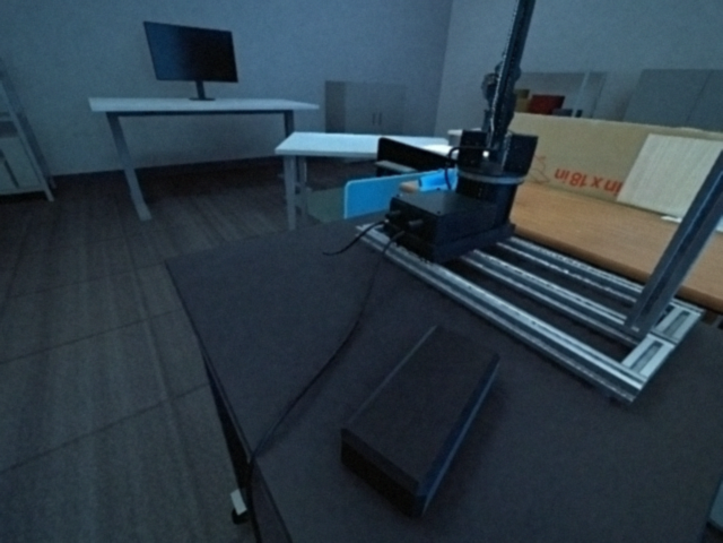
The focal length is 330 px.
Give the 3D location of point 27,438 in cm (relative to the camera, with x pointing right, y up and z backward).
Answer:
(-95.5, -47.7, -93.5)

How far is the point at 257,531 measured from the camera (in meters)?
0.245

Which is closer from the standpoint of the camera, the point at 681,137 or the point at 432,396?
the point at 432,396

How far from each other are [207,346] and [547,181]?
910mm

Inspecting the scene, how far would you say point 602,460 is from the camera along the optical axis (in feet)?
0.749

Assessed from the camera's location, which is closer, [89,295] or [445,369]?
[445,369]

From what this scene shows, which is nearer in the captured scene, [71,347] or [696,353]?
[696,353]

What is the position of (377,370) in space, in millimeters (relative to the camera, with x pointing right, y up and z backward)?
(15, -88, -291)

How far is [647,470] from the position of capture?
22.4 cm

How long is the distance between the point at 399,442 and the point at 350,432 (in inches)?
1.18

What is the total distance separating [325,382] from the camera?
0.277m

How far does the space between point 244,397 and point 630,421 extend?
30.6 cm

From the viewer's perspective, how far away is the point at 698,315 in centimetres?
34.3

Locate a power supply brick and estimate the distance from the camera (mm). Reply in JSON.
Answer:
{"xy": [391, 447], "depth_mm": 194}

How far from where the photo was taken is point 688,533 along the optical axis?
19.3cm

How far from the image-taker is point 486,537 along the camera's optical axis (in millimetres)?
187

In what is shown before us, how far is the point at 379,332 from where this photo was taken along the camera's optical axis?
33.6 centimetres

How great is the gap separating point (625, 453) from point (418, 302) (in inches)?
8.45
